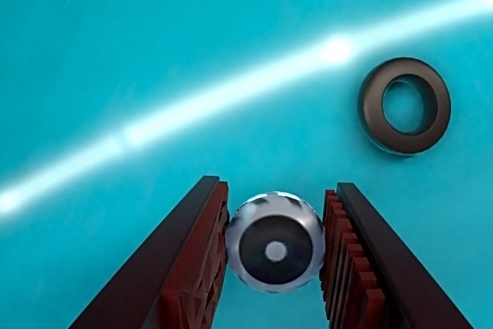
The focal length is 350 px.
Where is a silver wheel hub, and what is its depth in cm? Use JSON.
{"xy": [278, 262], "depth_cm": 7.0}
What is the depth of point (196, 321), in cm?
4.4
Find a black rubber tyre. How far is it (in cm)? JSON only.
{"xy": [435, 96], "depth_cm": 11.6}
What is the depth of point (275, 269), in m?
0.070
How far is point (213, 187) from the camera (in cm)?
7.1
